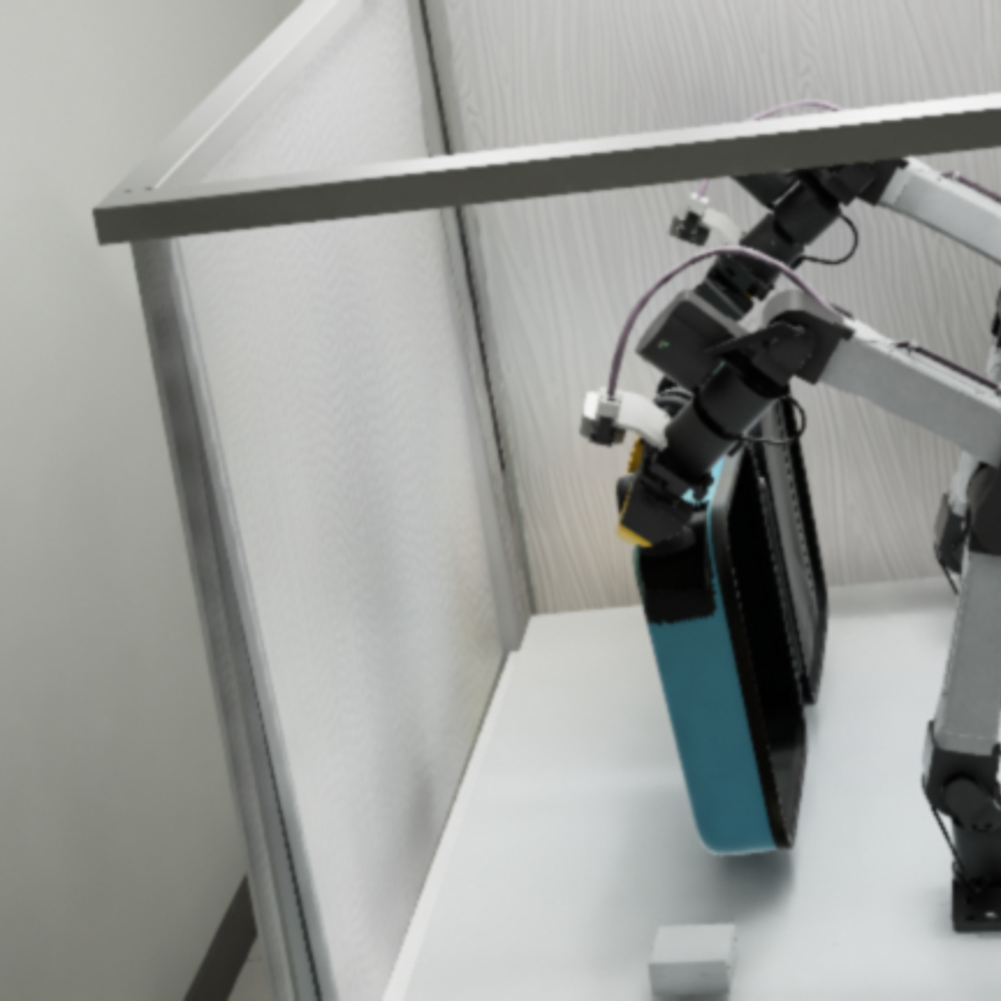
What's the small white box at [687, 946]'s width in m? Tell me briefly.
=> Around 0.09 m, I'd say.
